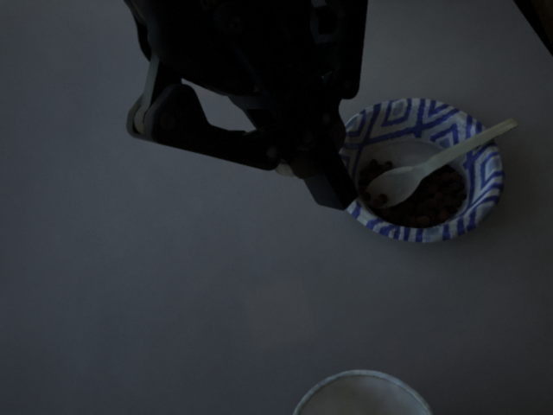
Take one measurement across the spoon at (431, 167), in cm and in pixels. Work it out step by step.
True size ~ 14.5 cm
Edge pixels: (370, 198), (518, 124)
Size in pixels = sqrt((518 - 370)**2 + (198 - 124)**2) = 165 px
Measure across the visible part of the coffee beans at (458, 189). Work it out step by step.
True size ~ 2.2 cm
Edge pixels: (448, 181), (467, 195)
Size in pixels = sqrt((467 - 448)**2 + (195 - 181)**2) = 24 px
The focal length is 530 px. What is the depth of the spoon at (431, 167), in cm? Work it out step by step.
Distance = focal length * true size / size in pixels = 530 * 14.5 / 165 = 46.6 cm
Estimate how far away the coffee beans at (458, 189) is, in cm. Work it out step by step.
Distance = focal length * true size / size in pixels = 530 * 2.2 / 24 = 48.6 cm
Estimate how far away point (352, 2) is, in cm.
23.2
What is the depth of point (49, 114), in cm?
59.3
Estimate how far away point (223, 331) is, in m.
0.453
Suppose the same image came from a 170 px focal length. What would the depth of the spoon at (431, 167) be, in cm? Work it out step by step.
Distance = focal length * true size / size in pixels = 170 * 14.5 / 165 = 14.9 cm
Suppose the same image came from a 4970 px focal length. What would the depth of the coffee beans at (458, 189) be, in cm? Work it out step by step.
Distance = focal length * true size / size in pixels = 4970 * 2.2 / 24 = 455.6 cm
